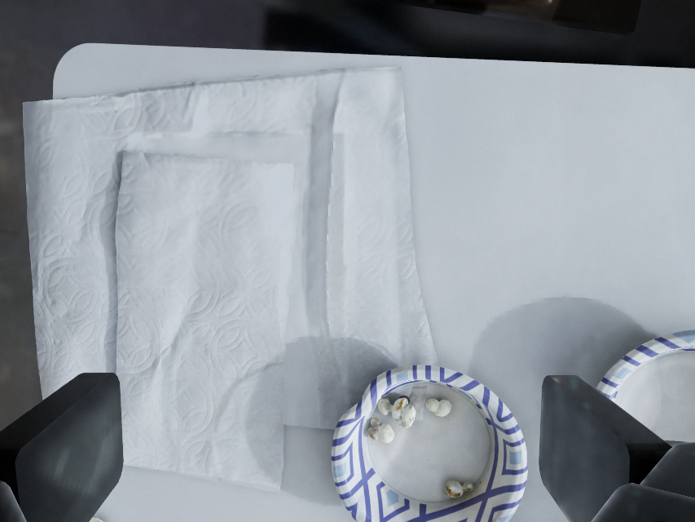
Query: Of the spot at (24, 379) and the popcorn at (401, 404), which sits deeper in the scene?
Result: The spot at (24, 379) sits farther back.
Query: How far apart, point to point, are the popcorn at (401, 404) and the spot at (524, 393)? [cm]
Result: roughly 9.8cm
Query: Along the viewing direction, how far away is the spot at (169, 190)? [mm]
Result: I'd estimate 511mm.
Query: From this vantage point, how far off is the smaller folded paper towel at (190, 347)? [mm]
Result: The camera is 523mm from the smaller folded paper towel at (190, 347).
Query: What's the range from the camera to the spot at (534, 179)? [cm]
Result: Maybe 46.3cm.
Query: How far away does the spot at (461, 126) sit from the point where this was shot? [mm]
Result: 468mm.
